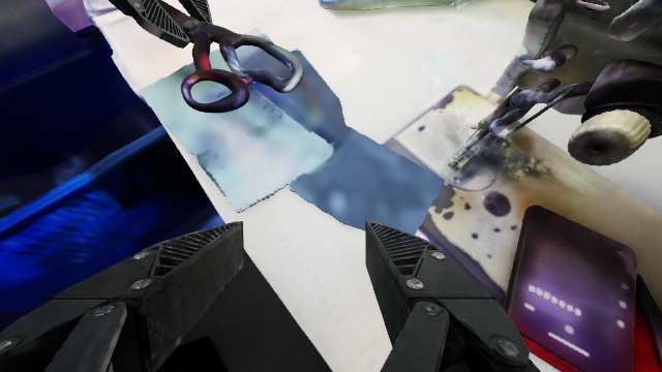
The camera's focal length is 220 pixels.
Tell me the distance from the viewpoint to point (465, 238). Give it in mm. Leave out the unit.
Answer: 225
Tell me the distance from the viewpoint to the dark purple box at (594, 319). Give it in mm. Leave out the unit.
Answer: 184
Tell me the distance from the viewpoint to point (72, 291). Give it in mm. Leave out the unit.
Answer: 62
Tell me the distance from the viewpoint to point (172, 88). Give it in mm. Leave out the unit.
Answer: 314
